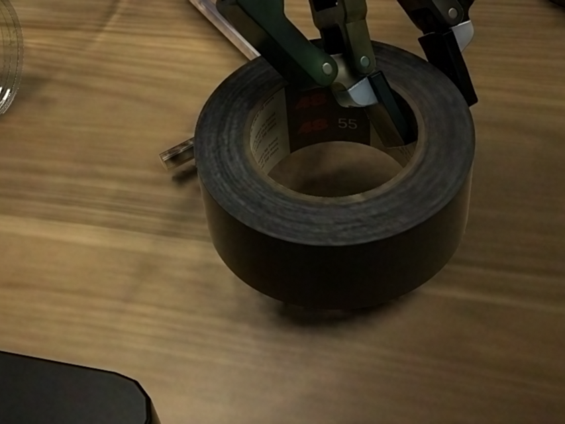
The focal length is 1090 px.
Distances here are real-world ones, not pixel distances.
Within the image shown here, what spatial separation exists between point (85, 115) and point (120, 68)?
46mm

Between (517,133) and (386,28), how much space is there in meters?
0.127

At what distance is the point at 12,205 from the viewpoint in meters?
0.614

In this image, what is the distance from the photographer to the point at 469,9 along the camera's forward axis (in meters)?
0.667

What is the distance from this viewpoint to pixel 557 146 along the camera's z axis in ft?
1.872

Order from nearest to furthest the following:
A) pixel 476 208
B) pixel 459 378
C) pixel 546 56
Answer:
pixel 459 378, pixel 476 208, pixel 546 56

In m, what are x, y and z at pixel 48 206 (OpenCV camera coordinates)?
(-0.131, -0.003, 0.609)

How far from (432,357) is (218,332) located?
103 millimetres

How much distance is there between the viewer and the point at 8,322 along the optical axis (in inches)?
21.73

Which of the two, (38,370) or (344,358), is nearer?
(38,370)

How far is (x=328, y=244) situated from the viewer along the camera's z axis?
45.6 cm

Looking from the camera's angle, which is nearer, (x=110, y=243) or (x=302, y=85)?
(x=302, y=85)

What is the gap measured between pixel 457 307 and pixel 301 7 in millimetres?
269

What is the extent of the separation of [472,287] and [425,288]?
0.022 m

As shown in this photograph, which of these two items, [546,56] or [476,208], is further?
[546,56]

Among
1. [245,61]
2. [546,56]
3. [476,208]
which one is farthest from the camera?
[245,61]

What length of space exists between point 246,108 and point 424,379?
0.484ft

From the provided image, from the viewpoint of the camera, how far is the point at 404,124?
1.642 feet

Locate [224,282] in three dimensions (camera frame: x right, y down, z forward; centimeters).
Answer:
(-2.9, 3.5, 54.5)

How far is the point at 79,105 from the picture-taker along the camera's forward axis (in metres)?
0.669

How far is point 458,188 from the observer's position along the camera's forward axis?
47.0cm

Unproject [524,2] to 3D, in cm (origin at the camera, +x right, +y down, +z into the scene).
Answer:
(14.6, -12.7, 66.2)

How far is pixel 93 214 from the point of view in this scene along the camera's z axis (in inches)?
23.50
